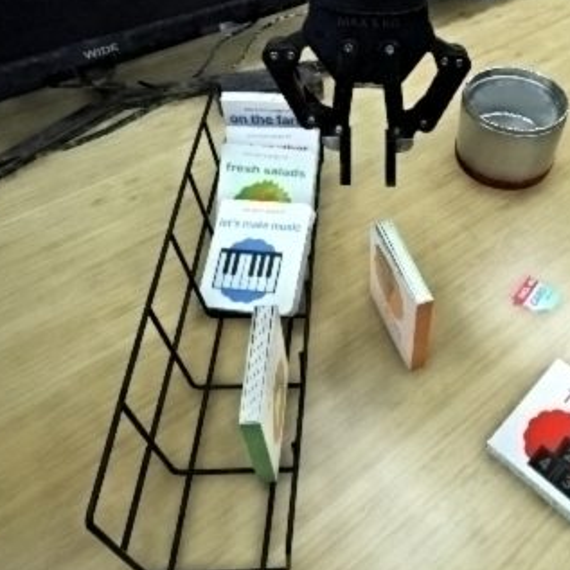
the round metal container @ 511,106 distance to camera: 64.8 cm
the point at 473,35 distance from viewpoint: 80.8 cm
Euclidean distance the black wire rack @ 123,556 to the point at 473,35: 74.8 cm
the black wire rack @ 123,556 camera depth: 40.5 cm
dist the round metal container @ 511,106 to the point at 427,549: 47.5 cm
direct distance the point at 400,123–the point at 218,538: 30.9 cm
